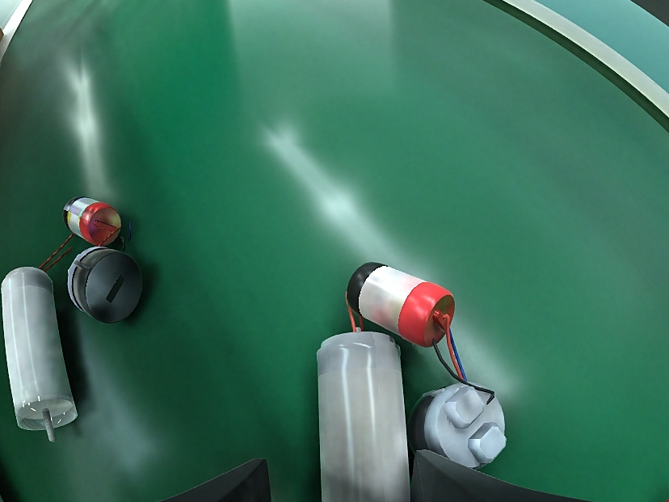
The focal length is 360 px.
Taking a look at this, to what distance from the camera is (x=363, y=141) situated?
0.459ft

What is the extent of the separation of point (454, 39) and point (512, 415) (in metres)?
0.204

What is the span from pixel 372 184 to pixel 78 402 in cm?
12.6

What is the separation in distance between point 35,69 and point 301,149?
0.940 feet

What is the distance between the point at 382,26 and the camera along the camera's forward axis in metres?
0.194

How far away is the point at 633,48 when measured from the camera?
20.9 cm

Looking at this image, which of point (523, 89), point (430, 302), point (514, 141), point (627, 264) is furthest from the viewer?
point (523, 89)

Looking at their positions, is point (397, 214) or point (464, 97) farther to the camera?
point (464, 97)

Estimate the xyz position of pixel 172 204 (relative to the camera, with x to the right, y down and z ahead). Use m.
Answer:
(-0.061, -0.018, 0.127)

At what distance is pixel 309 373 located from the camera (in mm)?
96

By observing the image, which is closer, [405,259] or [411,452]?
[411,452]

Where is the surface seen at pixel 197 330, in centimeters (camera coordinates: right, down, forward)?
(-4.1, 2.4, 10.3)

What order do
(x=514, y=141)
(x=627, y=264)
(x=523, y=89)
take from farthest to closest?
(x=523, y=89)
(x=514, y=141)
(x=627, y=264)

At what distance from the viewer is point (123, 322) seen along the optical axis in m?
0.104

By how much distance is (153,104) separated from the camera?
6.35 inches

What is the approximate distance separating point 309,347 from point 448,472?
2.28 inches

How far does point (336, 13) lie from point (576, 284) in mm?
212

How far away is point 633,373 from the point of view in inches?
3.51

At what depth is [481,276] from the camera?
0.109 m

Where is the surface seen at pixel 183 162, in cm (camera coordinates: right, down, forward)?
(-6.2, -3.6, 13.8)

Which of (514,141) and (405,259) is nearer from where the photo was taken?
(405,259)

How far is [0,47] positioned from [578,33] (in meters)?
0.635

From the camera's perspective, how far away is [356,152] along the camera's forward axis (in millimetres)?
137
